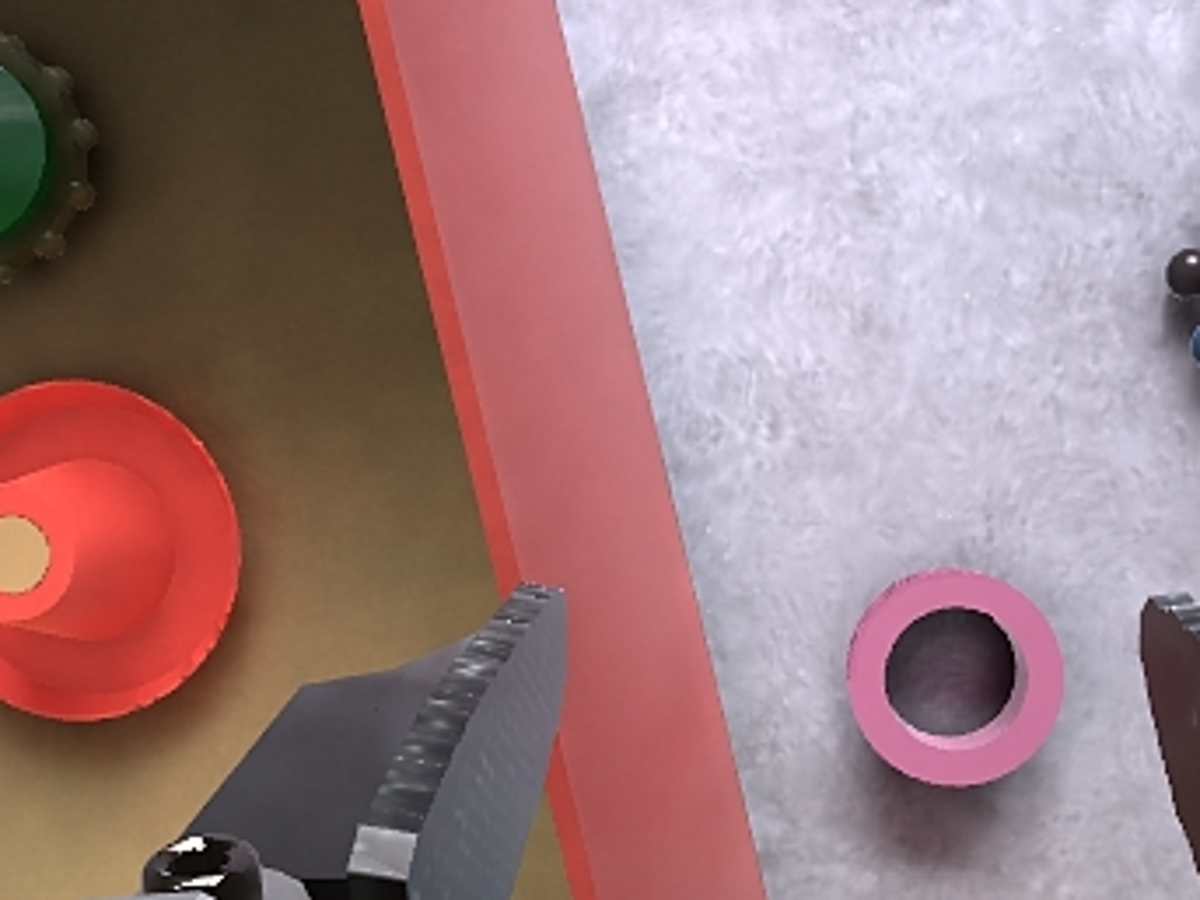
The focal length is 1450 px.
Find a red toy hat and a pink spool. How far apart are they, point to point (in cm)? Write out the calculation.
Red toy hat: pixel (71, 562), depth ≈ 26.2 cm
Pink spool: pixel (879, 618), depth ≈ 28.3 cm
Difference across the image ≈ 14.8 cm
Depth difference = 28.3 − 26.2 = 2.1 cm
Straight-line distance = √(difference across the image² + depth difference²) = √(14.8² + 2.1²) = 14.9 cm
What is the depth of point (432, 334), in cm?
28.5
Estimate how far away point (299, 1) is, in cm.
28.5
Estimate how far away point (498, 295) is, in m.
0.193
